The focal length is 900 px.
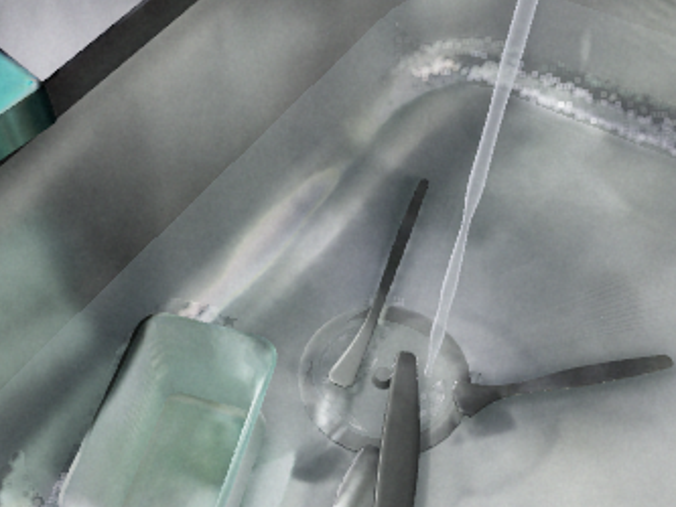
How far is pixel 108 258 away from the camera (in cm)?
40.7

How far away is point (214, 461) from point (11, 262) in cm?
13.8

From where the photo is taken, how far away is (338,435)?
0.438 metres

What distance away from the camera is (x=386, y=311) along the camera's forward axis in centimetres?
47.8

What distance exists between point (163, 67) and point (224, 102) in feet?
0.174

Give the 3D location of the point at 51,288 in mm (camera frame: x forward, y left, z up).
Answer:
(382, 125, -16)

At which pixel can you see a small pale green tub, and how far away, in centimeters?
(179, 424), 43.3 centimeters

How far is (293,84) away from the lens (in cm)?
47.4

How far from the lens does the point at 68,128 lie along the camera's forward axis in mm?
348

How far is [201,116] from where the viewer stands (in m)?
0.419

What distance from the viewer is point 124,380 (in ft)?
1.308

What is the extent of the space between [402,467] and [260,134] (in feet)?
0.590

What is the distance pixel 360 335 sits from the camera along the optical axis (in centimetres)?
46.3

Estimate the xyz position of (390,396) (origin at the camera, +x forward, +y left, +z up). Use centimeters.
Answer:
(43.9, -2.4, -6.8)
